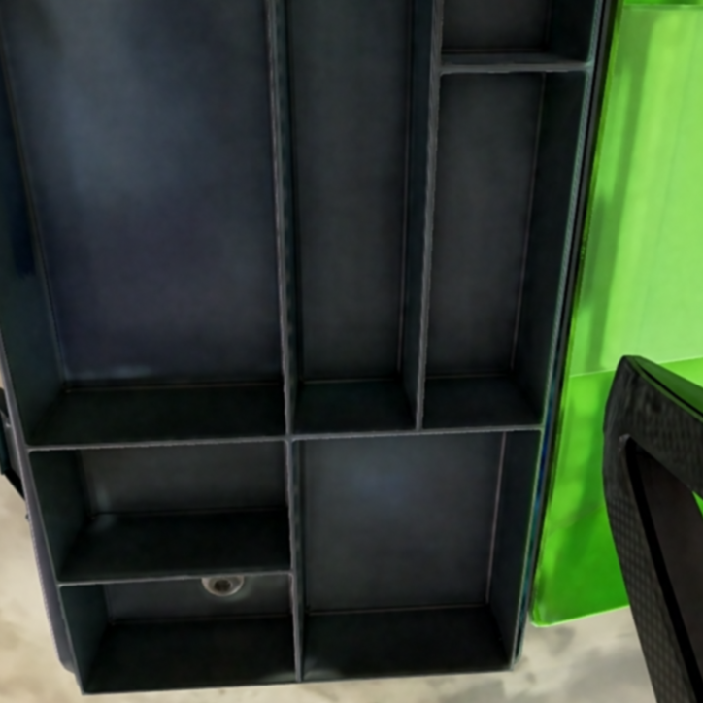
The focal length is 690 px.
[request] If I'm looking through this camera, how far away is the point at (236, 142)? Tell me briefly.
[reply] Roughly 9.0 in from the viewpoint.
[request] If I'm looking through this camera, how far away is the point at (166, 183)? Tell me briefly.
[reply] Roughly 9.2 in from the viewpoint.
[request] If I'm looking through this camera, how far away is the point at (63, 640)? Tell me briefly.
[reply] Roughly 11.5 in from the viewpoint.
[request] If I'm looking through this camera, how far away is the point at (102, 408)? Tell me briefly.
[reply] Roughly 10.1 in from the viewpoint.
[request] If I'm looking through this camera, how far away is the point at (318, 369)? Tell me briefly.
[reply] Roughly 10.7 in from the viewpoint.
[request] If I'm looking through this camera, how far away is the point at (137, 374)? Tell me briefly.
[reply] Roughly 10.4 in from the viewpoint.
